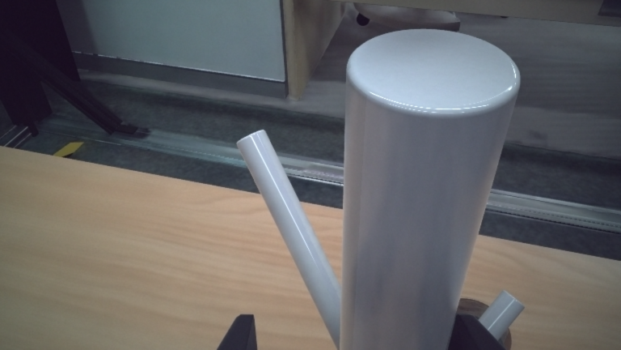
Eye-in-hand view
> From the camera's point of view, is the spot at pixel x=192, y=271 more than 210 millimetres away? (yes/no)
Yes
> Give the 3D distance separating the spot at pixel x=437, y=202 and the spot at pixel x=394, y=223. Use mm.
7
> In this picture, how far from the camera is the spot at pixel x=27, y=105 in mm?
1453
> Which would the camera see as farther away: the white peg stand at pixel x=426, y=115 or the spot at pixel x=225, y=318?
spot at pixel x=225, y=318
> For this image, determine the depth of the spot at pixel x=437, y=202. Use mm.
60
> Of the spot at pixel x=394, y=223 and the spot at pixel x=82, y=83, which one is farther from the camera?
spot at pixel x=82, y=83
